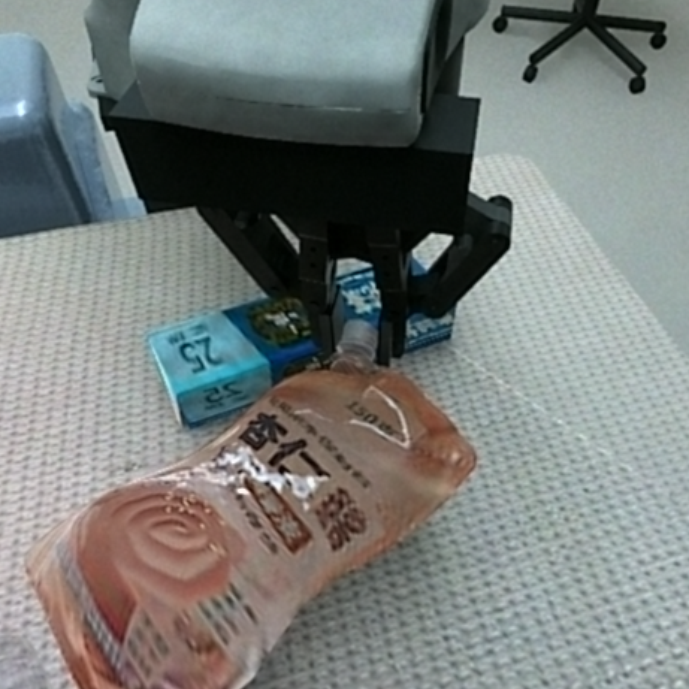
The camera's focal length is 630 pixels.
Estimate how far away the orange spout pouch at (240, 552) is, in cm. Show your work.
Actual size ≈ 18.5 cm
Edge pixels: (66, 663), (449, 420)
Size in the image = √((449 - 66)² + (663 - 420)²) = 454 px
Distance from the camera = focal length × actual size / size in the image = 630 × 18.5 / 454 = 25.7 cm
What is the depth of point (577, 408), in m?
0.49
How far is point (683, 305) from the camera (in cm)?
157.4
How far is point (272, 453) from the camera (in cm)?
28.2
